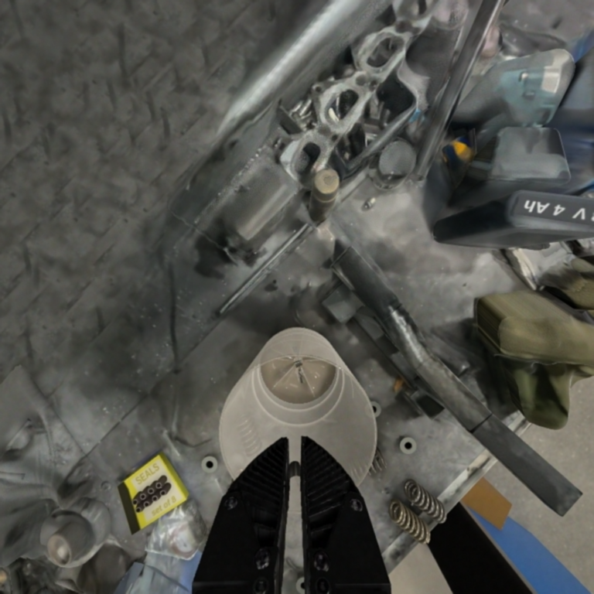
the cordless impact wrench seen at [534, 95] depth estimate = 23.7 centimeters
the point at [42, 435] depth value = 29.0 centimeters
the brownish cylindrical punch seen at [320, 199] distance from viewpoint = 24.8 centimeters
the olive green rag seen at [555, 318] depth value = 23.6 centimeters
